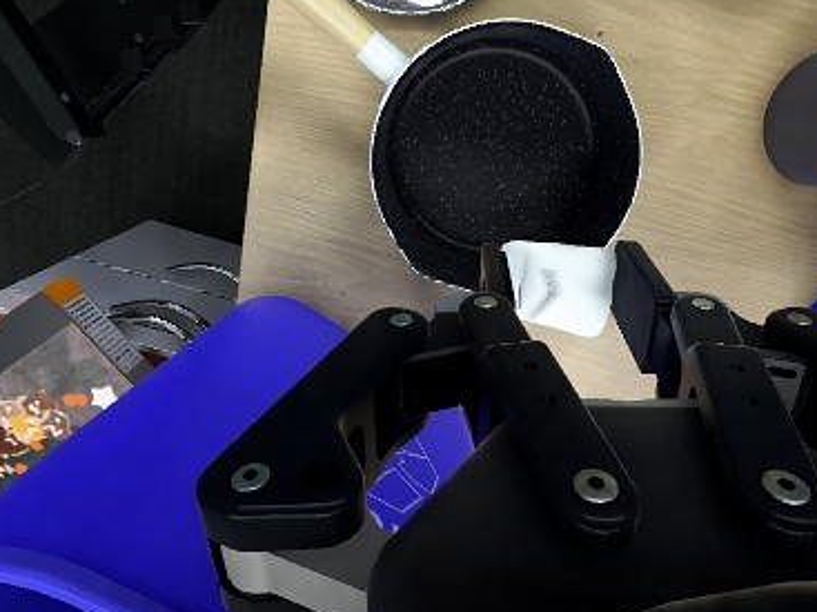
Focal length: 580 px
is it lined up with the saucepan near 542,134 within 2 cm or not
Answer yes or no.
No
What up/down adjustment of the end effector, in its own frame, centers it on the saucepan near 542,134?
Down: 2.2 cm
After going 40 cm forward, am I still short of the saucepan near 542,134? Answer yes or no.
No
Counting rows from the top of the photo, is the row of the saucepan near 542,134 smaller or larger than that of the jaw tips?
Smaller
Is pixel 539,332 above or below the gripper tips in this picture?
Below
